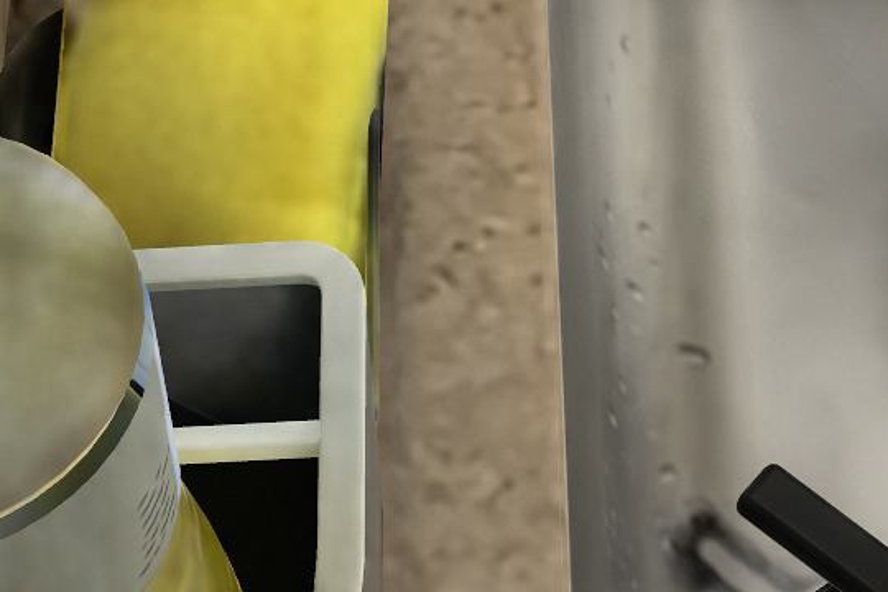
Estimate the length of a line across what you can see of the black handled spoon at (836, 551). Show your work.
Physical size: about 1.6 cm
Edges: (819, 575), (857, 524)
Apparent size = sqrt((857 - 819)^2 + (575 - 524)^2) = 64 px
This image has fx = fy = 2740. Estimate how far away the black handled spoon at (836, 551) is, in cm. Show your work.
Depth = focal length * physical size / apparent size = 2740 * 1.6 / 64 = 68.5 cm
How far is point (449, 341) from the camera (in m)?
0.591
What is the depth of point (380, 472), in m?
0.574
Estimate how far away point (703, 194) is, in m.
0.778
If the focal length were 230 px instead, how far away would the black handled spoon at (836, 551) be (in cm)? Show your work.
Depth = focal length * physical size / apparent size = 230 * 1.6 / 64 = 5.8 cm
